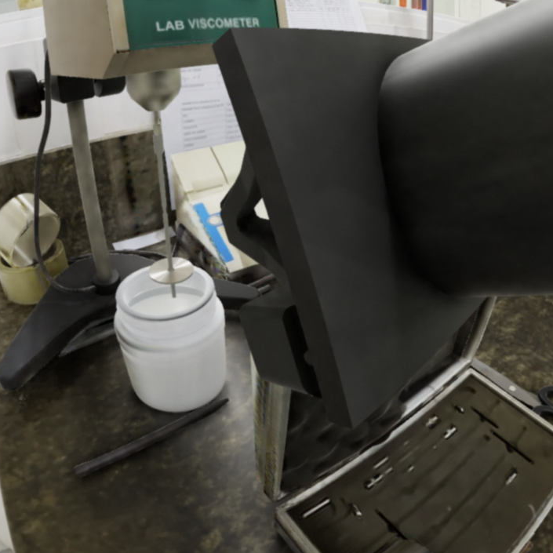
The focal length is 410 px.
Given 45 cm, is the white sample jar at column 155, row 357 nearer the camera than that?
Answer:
Yes
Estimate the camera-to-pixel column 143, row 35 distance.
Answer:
~14.5 cm
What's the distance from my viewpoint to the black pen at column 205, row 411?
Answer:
~32.8 cm
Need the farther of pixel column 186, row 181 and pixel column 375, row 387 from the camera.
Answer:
Pixel column 186, row 181
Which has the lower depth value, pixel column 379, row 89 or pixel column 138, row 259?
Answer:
Pixel column 379, row 89
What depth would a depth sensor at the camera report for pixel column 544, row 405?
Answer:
~32.1 cm
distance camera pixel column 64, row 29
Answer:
~17.3 cm
